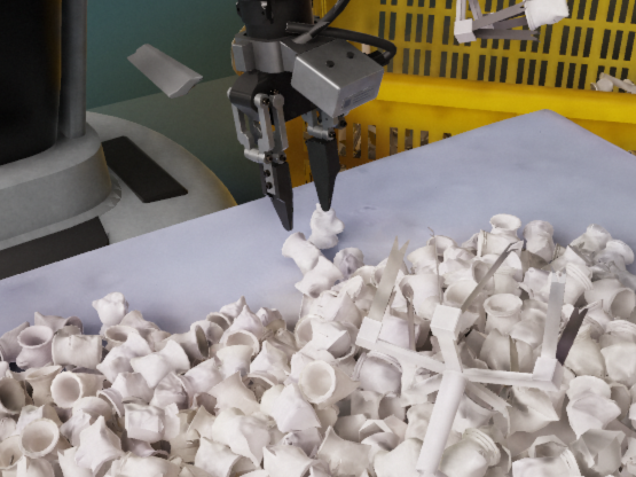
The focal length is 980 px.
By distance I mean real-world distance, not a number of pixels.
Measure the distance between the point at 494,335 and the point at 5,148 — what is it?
2.192 ft

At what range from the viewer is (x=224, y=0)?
248.7 centimetres

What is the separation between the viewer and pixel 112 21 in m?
2.383

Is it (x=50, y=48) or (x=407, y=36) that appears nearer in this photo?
(x=50, y=48)

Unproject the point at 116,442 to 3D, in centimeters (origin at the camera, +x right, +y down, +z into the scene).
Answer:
(-11.8, 11.9, 57.0)

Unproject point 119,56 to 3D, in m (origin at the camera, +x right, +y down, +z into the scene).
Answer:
(-0.446, -0.408, 2.204)

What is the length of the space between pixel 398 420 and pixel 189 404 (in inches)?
5.22

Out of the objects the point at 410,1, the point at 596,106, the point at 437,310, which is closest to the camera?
the point at 437,310

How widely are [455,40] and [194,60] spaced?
0.595m

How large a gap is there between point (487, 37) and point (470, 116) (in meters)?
0.461

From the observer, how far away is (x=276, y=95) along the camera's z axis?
0.695 m

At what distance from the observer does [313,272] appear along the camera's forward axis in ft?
2.451

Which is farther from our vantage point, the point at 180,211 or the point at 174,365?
the point at 180,211

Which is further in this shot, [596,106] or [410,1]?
[410,1]

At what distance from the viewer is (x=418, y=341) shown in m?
0.632

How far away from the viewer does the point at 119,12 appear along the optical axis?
2.433 m

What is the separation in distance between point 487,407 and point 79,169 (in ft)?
2.218

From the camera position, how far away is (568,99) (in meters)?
1.095

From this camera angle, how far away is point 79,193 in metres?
1.123

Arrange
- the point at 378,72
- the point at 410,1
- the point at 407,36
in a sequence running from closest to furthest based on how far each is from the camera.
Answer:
the point at 378,72, the point at 407,36, the point at 410,1

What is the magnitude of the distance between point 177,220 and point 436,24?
0.726m

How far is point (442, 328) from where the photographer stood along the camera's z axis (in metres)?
0.492

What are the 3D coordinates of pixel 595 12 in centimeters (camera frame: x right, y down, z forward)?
(66.7, -54.5, 237.9)
